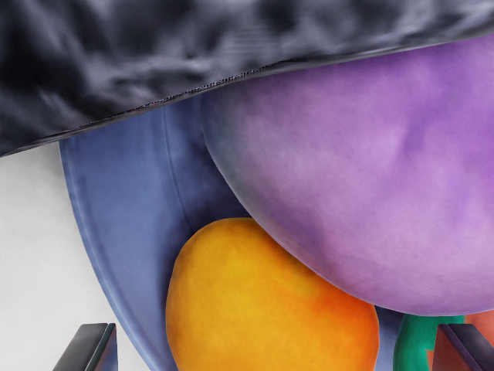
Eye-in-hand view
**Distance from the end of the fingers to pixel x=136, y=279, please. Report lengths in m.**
About 0.040 metres straight-line.

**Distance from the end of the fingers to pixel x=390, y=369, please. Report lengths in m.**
About 0.069 metres straight-line.

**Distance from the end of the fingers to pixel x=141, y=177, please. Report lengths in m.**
About 0.055 metres straight-line.

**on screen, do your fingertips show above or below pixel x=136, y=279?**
In the photo, the fingertips are below pixel x=136, y=279.

